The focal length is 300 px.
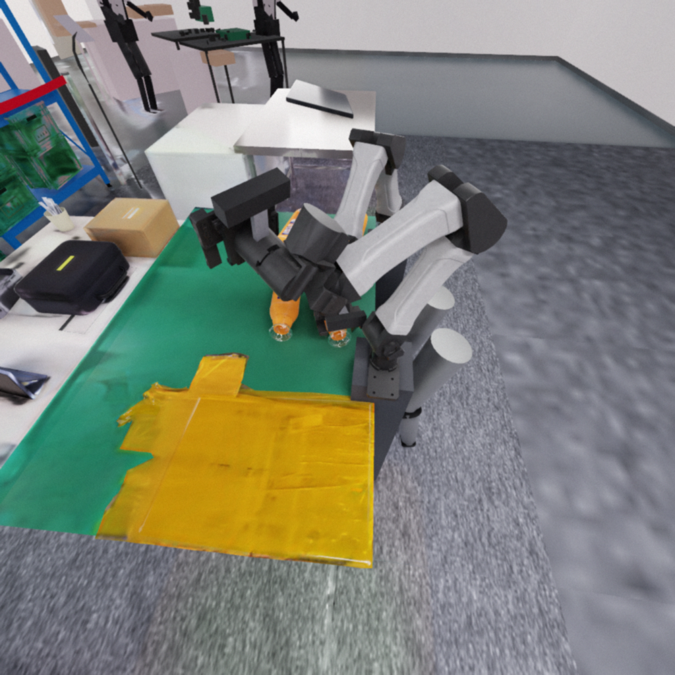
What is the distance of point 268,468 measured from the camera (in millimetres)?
642

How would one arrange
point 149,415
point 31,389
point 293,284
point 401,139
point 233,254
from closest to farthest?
point 293,284 < point 233,254 < point 401,139 < point 149,415 < point 31,389

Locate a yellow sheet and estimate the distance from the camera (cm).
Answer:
(247, 457), 65.7 cm

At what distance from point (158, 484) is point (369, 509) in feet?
1.44

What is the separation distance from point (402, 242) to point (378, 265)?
0.152 ft

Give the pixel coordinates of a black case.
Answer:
(75, 265)

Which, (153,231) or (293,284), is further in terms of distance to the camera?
(153,231)

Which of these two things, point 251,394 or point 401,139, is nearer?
point 401,139

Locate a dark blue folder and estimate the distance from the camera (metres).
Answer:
(26, 383), 0.775 metres

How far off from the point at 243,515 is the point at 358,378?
1.185 ft

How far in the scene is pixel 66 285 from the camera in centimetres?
87.8

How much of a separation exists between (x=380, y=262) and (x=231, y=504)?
546mm

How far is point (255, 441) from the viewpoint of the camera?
26.66 inches

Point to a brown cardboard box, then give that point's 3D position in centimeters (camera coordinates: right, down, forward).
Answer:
(123,227), at (-73.6, -38.0, 103.3)

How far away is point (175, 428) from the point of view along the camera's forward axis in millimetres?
699

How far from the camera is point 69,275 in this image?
35.57 inches

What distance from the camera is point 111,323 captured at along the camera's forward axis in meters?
0.90

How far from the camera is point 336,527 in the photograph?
0.58 m

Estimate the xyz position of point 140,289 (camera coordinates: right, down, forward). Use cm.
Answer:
(-65.2, -16.0, 99.1)

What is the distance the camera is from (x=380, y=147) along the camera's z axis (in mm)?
594

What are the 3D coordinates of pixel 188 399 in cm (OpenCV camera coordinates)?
(-36.9, 15.5, 74.5)
